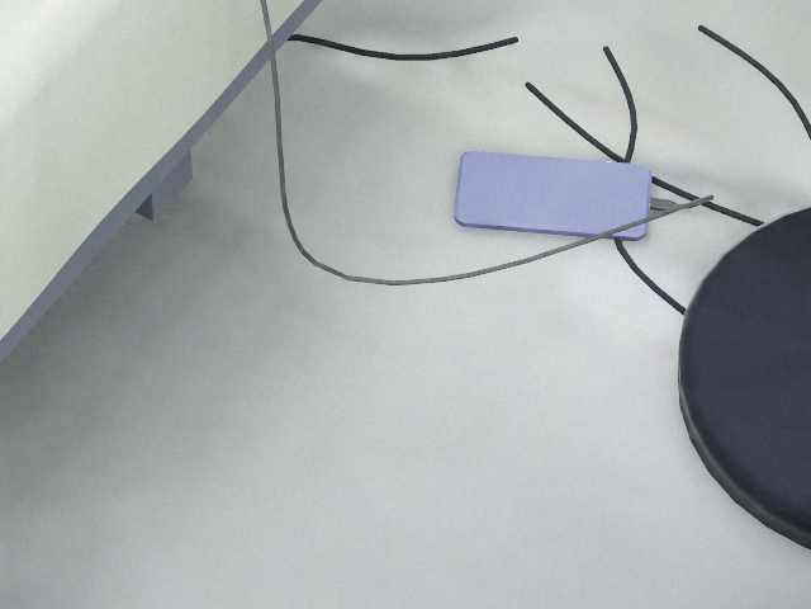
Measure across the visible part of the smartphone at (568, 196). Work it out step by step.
Physical span ~ 16.8 cm
Endpoints: (456, 187), (649, 203)
Span in pixels = sqrt((649 - 456)**2 + (203 - 187)**2) = 194 px
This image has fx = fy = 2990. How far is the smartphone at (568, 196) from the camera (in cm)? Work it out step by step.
Depth = focal length * physical span / span in pixels = 2990 * 16.8 / 194 = 258.9 cm
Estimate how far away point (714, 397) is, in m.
2.402
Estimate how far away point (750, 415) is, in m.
2.389
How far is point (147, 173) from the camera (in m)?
2.325
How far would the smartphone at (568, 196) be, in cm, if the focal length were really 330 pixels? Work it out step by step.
Depth = focal length * physical span / span in pixels = 330 * 16.8 / 194 = 28.6 cm
